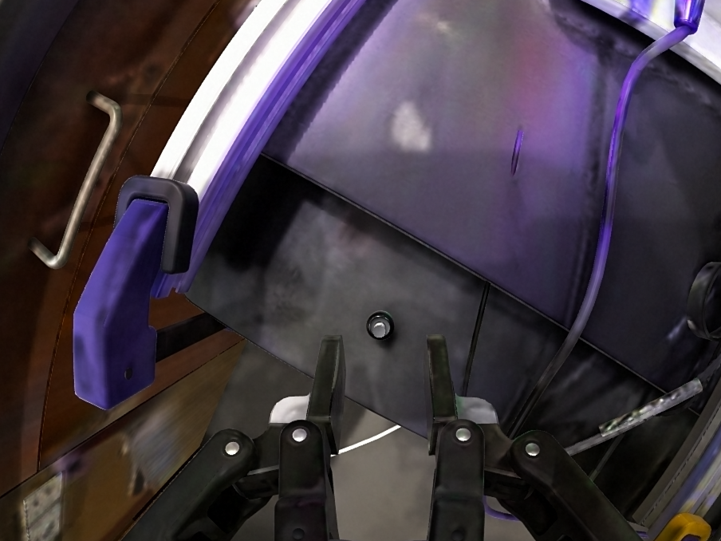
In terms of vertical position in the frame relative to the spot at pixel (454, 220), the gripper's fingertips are further down.
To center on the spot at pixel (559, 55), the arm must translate right.
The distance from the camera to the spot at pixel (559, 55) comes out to 14.1 centimeters.
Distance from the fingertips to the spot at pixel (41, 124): 21.2 centimeters.
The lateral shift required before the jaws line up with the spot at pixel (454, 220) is 2.6 centimeters right.
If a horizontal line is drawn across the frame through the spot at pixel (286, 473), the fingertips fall above it.
